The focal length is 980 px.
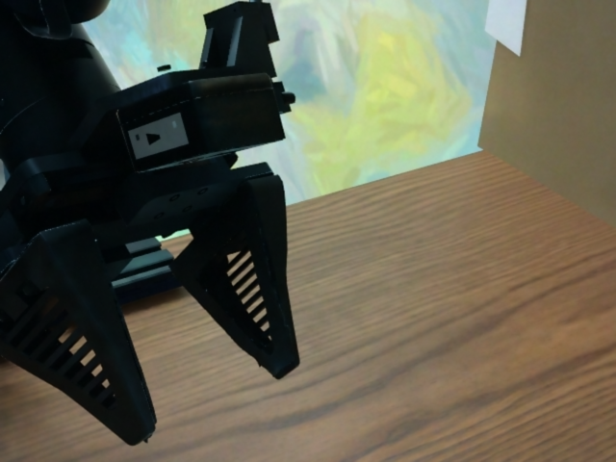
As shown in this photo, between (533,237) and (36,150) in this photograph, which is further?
(533,237)

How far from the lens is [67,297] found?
333mm

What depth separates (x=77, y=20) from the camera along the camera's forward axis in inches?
15.03

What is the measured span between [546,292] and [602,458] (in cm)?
17.0

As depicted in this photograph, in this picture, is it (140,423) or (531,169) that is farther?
(531,169)

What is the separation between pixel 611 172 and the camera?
0.800m

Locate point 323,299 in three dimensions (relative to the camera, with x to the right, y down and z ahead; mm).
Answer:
(11, 49, 700)

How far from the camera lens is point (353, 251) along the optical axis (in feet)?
2.482

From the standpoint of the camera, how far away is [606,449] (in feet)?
1.926

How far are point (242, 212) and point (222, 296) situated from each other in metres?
0.043

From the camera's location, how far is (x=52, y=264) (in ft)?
1.076

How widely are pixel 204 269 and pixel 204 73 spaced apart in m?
0.119

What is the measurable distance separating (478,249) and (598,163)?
133mm

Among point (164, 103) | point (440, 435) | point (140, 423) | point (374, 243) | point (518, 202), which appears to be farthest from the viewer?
point (518, 202)

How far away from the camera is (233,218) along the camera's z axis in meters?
0.406

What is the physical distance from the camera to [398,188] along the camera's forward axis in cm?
84.7

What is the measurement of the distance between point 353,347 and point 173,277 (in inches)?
5.50

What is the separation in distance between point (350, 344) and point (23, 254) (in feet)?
1.168

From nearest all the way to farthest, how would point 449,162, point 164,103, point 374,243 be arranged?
point 164,103 → point 374,243 → point 449,162

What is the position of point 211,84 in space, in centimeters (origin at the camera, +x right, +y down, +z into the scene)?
(-3.1, -4.7, 31.7)

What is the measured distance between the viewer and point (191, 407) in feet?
1.959

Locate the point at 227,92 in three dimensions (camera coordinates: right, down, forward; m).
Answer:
(-0.026, -0.045, 0.322)

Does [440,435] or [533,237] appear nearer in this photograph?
[440,435]
